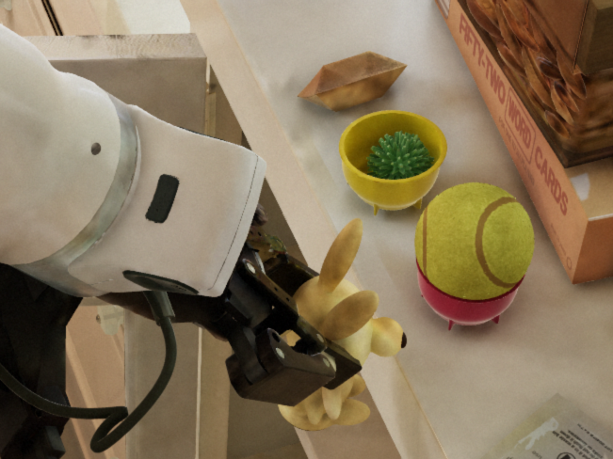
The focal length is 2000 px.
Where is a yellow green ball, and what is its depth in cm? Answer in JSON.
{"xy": [487, 253], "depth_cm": 103.8}
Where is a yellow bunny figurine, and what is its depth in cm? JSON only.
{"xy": [328, 291], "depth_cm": 101.5}
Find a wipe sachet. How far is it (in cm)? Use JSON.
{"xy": [548, 451], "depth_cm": 103.9}
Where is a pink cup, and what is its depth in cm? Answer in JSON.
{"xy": [475, 315], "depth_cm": 107.2}
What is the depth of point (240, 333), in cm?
93.0
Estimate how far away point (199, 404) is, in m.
1.735
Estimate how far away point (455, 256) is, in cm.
104.0
